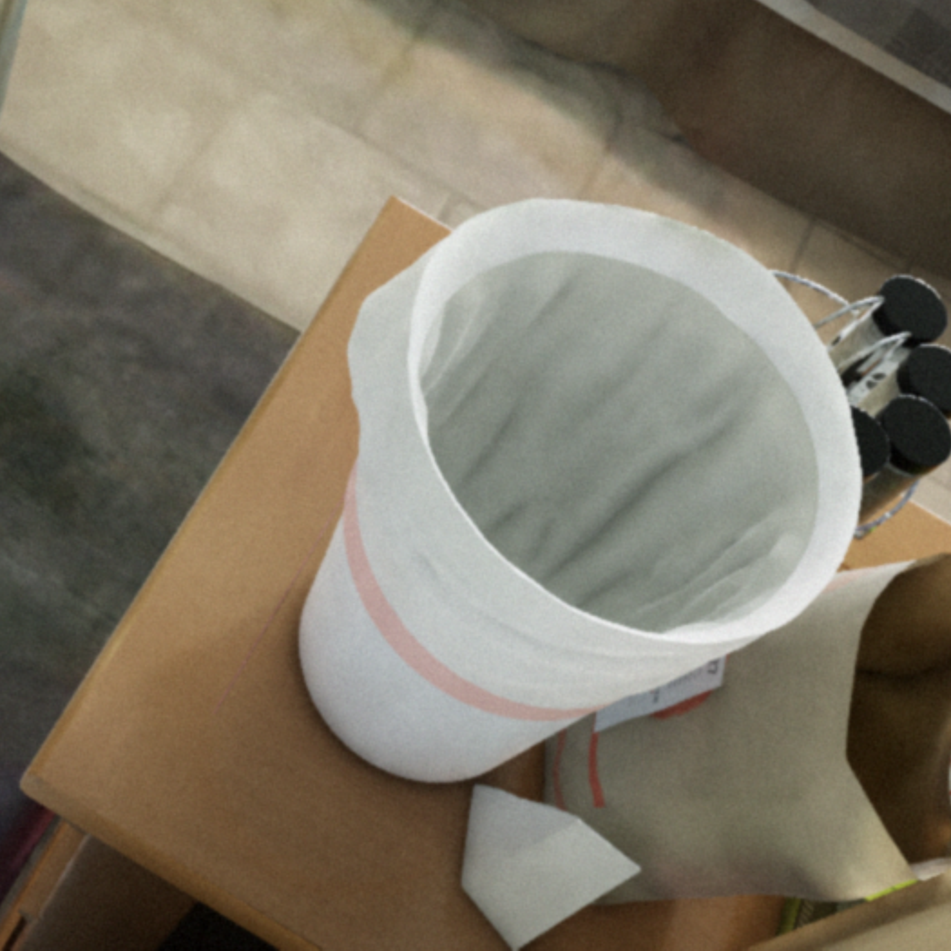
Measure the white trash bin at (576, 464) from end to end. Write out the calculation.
Real size ~ 30.5 cm
Opposite edges: (317, 574), (814, 330)
Apparent size = sqrt((814 - 317)**2 + (574 - 330)**2) = 554 px
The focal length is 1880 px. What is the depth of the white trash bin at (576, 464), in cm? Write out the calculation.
Distance from the camera = focal length * real size / apparent size = 1880 * 30.5 / 554 = 103.5 cm
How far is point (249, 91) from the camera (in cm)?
253.5
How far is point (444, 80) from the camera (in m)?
2.648
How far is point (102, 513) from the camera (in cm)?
213.0
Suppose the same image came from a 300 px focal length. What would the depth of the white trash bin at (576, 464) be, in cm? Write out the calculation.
Distance from the camera = focal length * real size / apparent size = 300 * 30.5 / 554 = 16.5 cm
